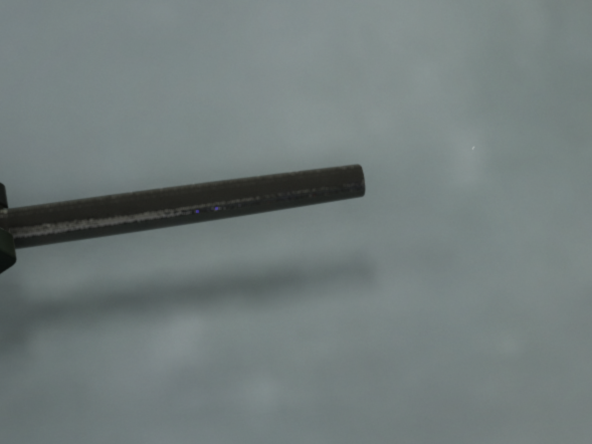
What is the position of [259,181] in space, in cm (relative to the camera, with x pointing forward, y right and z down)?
(45.3, -0.8, -0.9)

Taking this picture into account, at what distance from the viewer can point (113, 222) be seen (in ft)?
1.469

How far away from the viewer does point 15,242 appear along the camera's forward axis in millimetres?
446

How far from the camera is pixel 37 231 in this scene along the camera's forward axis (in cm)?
44.6

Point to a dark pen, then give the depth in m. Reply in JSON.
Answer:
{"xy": [31, 233], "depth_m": 0.446}

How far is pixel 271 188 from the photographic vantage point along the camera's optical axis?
0.452 m

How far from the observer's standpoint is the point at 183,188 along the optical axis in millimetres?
452

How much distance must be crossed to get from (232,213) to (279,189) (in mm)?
12

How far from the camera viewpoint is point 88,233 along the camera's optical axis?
17.65 inches

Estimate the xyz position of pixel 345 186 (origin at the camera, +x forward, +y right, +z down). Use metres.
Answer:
(0.455, 0.011, -0.008)

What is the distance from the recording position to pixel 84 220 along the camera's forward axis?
0.447 m

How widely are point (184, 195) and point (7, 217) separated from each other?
0.133 feet

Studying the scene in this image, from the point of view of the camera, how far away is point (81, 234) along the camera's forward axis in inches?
17.64

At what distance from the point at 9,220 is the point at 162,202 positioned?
3.5 cm

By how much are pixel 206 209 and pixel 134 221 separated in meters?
0.017
